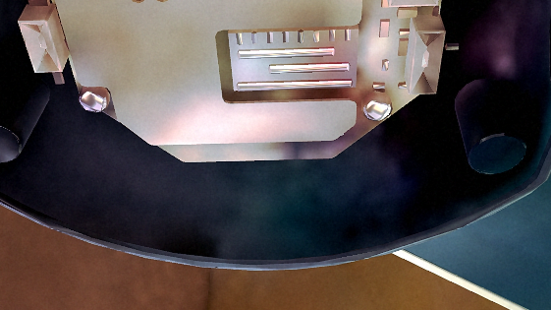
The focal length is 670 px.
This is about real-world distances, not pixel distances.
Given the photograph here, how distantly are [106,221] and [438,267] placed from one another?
167 mm

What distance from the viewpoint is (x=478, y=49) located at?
0.10 meters

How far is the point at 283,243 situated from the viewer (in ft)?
0.35

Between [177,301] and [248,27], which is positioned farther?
[177,301]

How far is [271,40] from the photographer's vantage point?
8.8 centimetres

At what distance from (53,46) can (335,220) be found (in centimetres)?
5.0

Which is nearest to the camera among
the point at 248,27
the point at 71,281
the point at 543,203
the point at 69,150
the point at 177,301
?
the point at 248,27

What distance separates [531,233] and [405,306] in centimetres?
37.4

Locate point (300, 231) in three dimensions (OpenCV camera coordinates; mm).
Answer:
(4, 12, 107)

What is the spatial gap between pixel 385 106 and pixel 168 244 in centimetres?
3.9

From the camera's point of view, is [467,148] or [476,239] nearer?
[467,148]

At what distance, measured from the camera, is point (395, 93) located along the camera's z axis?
0.10 metres

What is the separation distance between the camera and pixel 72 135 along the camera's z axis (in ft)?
0.35

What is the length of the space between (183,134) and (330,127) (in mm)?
21

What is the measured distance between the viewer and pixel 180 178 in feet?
0.37

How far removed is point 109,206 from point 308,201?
0.03 meters

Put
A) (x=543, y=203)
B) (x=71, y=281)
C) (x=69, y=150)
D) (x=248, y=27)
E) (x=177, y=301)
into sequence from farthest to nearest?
(x=177, y=301), (x=71, y=281), (x=543, y=203), (x=69, y=150), (x=248, y=27)

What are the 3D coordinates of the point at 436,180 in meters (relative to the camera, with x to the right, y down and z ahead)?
(0.024, 0.004, 0.102)

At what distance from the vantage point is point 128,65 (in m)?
0.09

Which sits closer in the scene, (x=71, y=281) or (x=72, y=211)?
(x=72, y=211)

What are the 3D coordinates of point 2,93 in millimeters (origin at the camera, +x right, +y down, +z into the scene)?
(-39, -9, 95)

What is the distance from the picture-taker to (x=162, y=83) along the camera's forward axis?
92mm

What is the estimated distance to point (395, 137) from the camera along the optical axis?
11.1 cm
